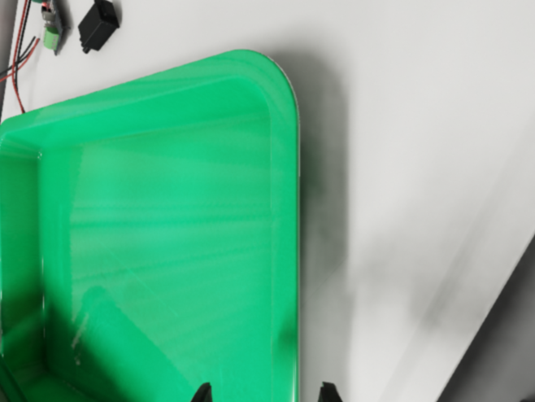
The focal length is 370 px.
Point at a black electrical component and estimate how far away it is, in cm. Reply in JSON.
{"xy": [96, 25], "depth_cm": 26.4}
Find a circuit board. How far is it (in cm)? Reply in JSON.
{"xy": [52, 22], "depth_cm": 31.4}
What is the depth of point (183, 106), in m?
0.203
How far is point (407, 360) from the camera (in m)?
0.157
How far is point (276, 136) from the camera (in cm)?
15.3
